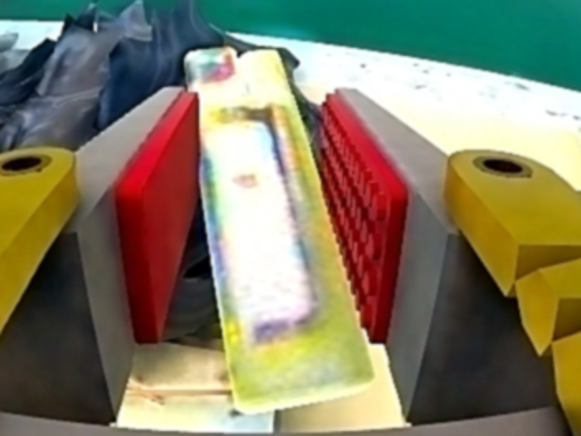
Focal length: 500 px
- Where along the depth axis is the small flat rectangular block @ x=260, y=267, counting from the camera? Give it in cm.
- Roughly 9.4 cm
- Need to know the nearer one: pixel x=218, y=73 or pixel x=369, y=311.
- Pixel x=369, y=311
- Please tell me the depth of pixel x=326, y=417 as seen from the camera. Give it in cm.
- Roughly 17.2 cm
